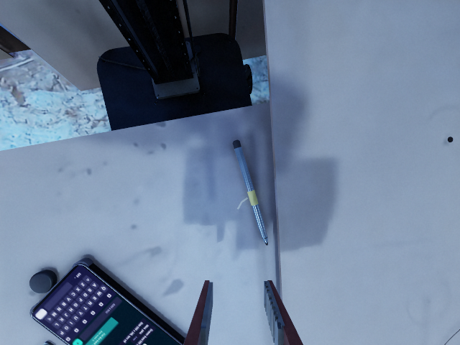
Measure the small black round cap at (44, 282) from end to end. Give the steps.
True span ≈ 2.3 cm
Edge pixels: (35, 273), (51, 289)
Apparent span = sqrt((51 - 35)^2 + (289 - 273)^2) = 23 px
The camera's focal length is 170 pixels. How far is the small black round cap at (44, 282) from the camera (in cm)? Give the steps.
Distance from the camera = focal length * true span / apparent span = 170 * 2.3 / 23 = 17.0 cm
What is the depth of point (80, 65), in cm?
78.0
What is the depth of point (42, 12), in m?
0.583
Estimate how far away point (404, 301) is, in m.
0.184
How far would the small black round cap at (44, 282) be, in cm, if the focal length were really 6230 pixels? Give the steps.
Distance from the camera = focal length * true span / apparent span = 6230 * 2.3 / 23 = 623.0 cm
